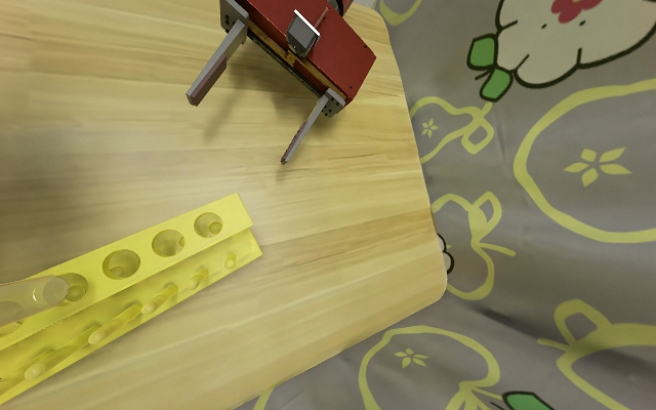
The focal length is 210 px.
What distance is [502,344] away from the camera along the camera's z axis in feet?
0.867

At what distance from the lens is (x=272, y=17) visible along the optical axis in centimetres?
20.6

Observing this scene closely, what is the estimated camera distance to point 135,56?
245 mm

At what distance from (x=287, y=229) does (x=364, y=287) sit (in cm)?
15.5

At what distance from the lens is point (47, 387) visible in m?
0.183

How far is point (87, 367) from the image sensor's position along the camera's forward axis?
194 mm

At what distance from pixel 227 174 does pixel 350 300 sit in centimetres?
25.3

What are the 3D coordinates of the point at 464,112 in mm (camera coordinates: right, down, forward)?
(235, -159, 352)

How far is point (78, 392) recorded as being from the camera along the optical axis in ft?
0.622

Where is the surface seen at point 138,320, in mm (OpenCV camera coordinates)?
(-188, 115, 204)

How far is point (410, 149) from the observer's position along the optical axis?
41.3 centimetres

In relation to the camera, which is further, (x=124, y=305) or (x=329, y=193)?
(x=329, y=193)

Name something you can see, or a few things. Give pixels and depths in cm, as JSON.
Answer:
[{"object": "clear test tube", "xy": [52, 288], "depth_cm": 11.3}]

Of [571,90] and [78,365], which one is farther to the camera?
[571,90]

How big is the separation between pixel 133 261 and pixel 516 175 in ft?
1.591

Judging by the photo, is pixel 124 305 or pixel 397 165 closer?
pixel 124 305

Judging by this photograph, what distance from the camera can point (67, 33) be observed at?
222 millimetres

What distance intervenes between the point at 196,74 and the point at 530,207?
487mm
